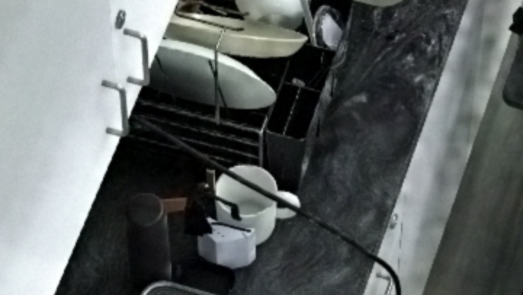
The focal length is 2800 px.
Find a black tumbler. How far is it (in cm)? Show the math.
Pixel: (157, 265)
Opposite edges: (126, 244), (168, 241)
Apparent size = √((168 - 126)² + (244 - 241)²) = 42 px
Actual size ≈ 5.8 cm
Distance = focal length · actual size / apparent size = 2800 · 5.8 / 42 = 386.7 cm
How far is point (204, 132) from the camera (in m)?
4.089
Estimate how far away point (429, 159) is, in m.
4.411
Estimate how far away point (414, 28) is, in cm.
421.5
